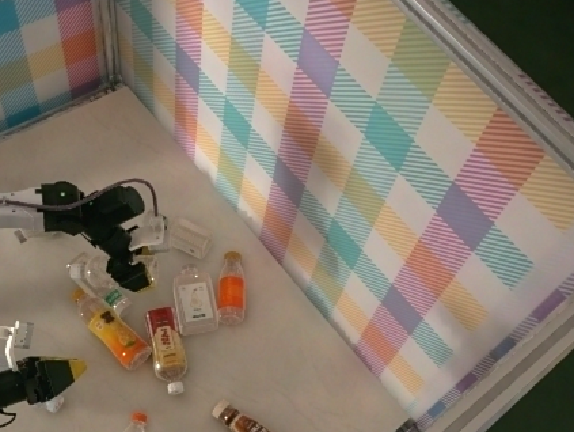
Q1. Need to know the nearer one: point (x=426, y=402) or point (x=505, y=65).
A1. point (x=505, y=65)

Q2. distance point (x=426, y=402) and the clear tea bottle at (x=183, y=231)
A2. 0.66 meters

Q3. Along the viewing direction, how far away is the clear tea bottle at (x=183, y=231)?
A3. 1.70 meters

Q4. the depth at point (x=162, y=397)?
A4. 1.55 meters

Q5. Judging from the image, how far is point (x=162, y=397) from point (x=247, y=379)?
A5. 0.18 meters

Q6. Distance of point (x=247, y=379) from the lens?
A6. 1.59 meters

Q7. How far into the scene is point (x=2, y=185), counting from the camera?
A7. 1.76 meters

